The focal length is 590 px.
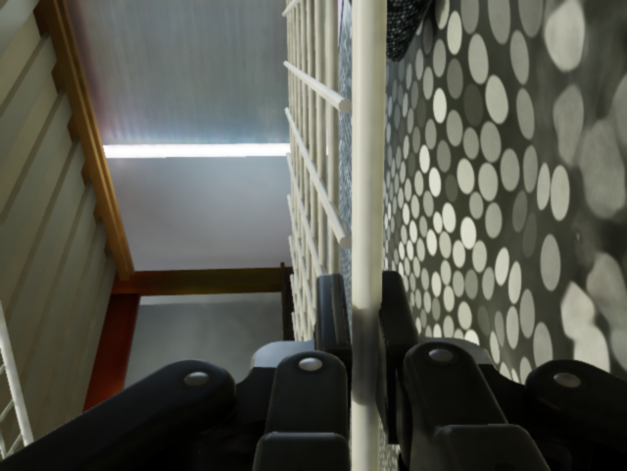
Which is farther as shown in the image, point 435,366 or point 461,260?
point 461,260

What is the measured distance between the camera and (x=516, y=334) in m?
0.46

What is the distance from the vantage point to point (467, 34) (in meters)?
0.54

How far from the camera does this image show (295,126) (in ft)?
0.90

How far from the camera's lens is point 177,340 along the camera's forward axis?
1.94m

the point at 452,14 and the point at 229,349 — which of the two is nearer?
the point at 452,14

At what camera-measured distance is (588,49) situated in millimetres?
320

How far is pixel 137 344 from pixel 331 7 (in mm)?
1929

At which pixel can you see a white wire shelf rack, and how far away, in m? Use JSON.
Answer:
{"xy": [307, 220], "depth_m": 0.223}

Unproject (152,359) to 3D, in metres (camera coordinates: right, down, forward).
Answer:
(-0.518, 0.399, 1.884)

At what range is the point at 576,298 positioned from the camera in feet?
1.15

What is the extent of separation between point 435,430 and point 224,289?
1.87 metres

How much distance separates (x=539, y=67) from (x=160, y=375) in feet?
1.24

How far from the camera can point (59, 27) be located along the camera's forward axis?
1324mm

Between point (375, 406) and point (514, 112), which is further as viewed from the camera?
point (514, 112)

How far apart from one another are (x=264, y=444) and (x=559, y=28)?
355 mm

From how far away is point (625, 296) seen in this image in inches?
11.51

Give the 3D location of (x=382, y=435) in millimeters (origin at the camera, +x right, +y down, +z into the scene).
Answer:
(107, 309, 907)
